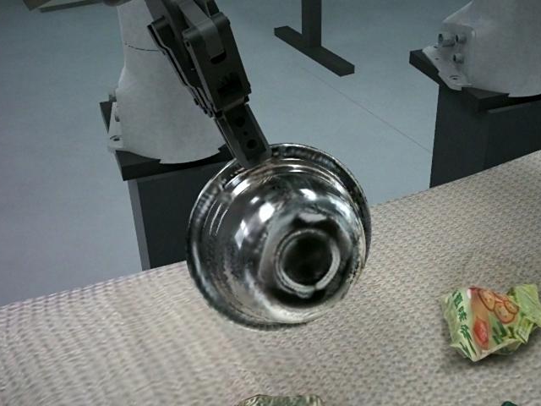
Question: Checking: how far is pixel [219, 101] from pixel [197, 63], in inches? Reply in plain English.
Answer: The direct distance between pixel [219, 101] and pixel [197, 63] works out to 1.2 in.

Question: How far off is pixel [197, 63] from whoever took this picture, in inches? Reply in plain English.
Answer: From the viewpoint of this photo, pixel [197, 63] is 15.7 in away.

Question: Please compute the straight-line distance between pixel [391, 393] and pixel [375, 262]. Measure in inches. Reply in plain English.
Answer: In the real scene, pixel [391, 393] and pixel [375, 262] are separated by 6.8 in, point to point.

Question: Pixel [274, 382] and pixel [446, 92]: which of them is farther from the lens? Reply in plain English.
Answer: When pixel [274, 382] and pixel [446, 92] are compared by camera distance, the farther is pixel [446, 92].

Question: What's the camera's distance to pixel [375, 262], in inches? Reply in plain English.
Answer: Pixel [375, 262] is at a depth of 28.5 in.

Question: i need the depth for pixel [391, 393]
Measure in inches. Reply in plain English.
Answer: From where the picture was taken, pixel [391, 393] is about 22.8 in away.

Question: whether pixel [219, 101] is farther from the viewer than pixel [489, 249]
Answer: No

